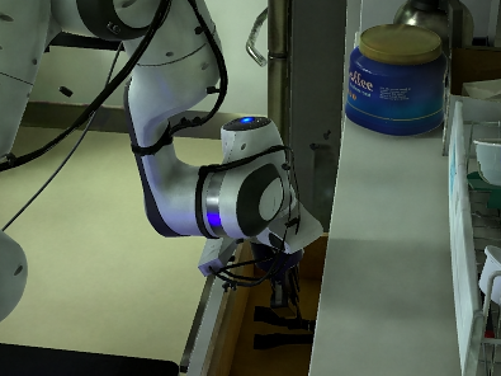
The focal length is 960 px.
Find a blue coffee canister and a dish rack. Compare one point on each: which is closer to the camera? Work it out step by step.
Blue coffee canister: at (383, 94), depth ≈ 169.8 cm
Dish rack: at (461, 234), depth ≈ 125.8 cm
Depths: 125.8 < 169.8
Closer: dish rack
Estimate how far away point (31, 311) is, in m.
2.643
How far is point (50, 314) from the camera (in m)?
2.633
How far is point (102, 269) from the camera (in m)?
2.810
